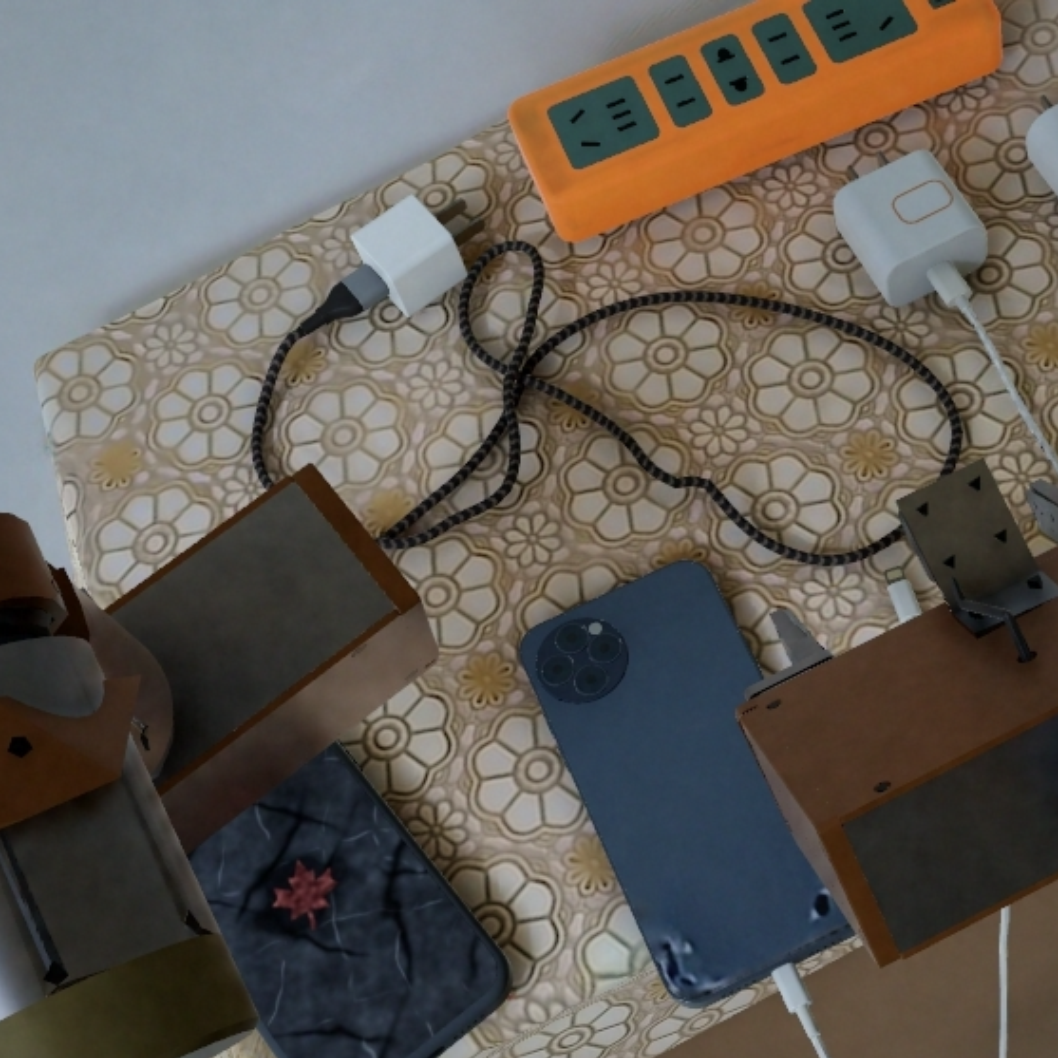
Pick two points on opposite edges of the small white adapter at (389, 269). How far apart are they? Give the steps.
Real span ≈ 6.5 cm
Endpoints: (303, 328), (448, 229)
Apparent span = √((448 − 303)² + (328 − 229)²) = 176 px
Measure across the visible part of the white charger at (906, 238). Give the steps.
Real span ≈ 4.4 cm
Endpoints: (864, 268), (964, 200)
Apparent span = √((964 − 864)² + (268 − 200)²) = 121 px
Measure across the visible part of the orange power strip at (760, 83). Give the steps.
Real span ≈ 6.2 cm
Endpoints: (731, 11), (789, 155)
Apparent span = √((789 − 731)² + (155 − 11)²) = 155 px
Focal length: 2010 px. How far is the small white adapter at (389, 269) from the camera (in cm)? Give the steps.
Depth = focal length × real span ÷ apparent span = 2010 × 6.5 ÷ 176 = 74.2 cm
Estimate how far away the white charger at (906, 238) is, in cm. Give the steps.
Depth = focal length × real span ÷ apparent span = 2010 × 4.4 ÷ 121 = 73.1 cm
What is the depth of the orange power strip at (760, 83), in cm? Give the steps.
Depth = focal length × real span ÷ apparent span = 2010 × 6.2 ÷ 155 = 80.4 cm
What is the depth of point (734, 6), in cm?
84.4
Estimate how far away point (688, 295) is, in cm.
74.6
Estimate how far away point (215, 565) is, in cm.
47.5
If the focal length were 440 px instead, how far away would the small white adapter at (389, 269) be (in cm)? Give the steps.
Depth = focal length × real span ÷ apparent span = 440 × 6.5 ÷ 176 = 16.2 cm
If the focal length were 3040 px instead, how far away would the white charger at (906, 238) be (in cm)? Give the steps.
Depth = focal length × real span ÷ apparent span = 3040 × 4.4 ÷ 121 = 110.5 cm
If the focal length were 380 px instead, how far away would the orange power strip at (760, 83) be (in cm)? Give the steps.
Depth = focal length × real span ÷ apparent span = 380 × 6.2 ÷ 155 = 15.2 cm
